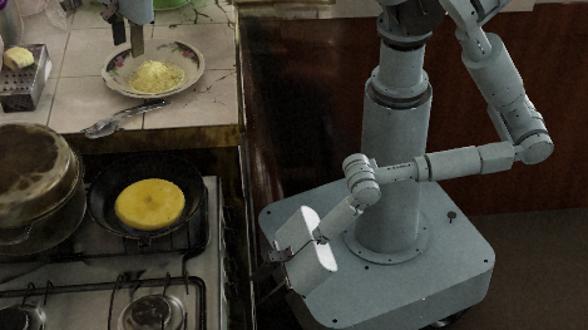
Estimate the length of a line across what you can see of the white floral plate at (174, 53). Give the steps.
True size ≈ 22.9 cm
Opposite edges: (101, 67), (204, 67)
Size in the image = 204 - 101 = 103 px
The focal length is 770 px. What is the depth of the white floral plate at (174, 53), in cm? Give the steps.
Depth = focal length × true size / size in the image = 770 × 22.9 / 103 = 171.2 cm
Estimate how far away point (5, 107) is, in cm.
167.6
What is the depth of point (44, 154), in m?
1.431
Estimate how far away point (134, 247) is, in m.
1.545
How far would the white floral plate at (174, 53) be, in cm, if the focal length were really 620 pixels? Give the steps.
Depth = focal length × true size / size in the image = 620 × 22.9 / 103 = 137.8 cm
